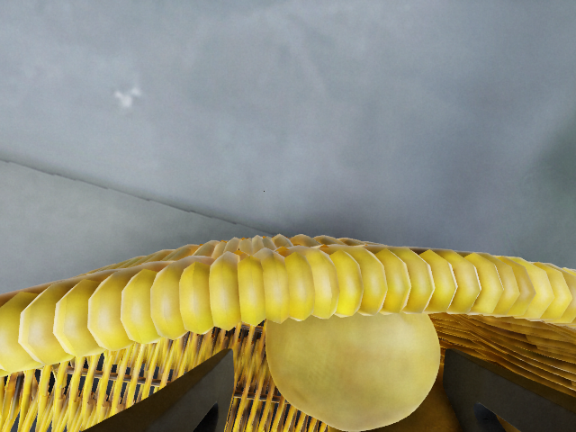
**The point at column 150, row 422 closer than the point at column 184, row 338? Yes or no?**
Yes.

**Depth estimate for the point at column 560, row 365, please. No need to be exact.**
6 centimeters.

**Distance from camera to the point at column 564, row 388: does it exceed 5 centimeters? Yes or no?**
Yes.

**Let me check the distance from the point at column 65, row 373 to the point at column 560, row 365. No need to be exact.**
17 centimeters.

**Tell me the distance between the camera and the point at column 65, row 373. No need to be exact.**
10 centimeters.

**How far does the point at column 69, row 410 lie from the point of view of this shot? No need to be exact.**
10 centimeters.

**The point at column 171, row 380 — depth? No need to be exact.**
11 centimeters.

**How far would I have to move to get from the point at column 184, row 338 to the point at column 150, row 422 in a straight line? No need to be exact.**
7 centimeters.

